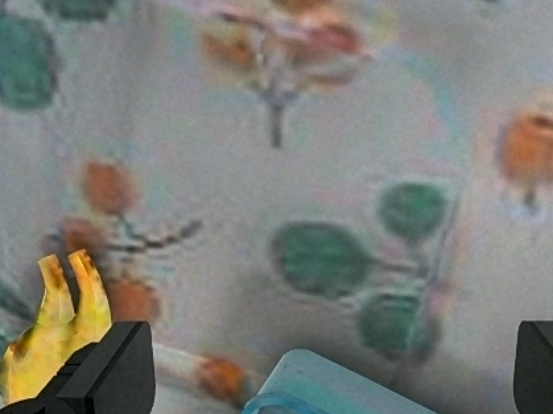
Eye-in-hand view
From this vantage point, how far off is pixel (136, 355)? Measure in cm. It's roughly 13.7cm from the lens.
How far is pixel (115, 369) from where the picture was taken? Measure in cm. Roughly 12.3cm from the viewpoint.
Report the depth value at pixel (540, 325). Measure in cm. Its depth is about 13.4cm.
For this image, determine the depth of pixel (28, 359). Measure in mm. Approximately 245mm.
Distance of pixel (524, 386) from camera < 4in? No.
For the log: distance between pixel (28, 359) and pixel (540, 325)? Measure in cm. Close to 19.1cm.
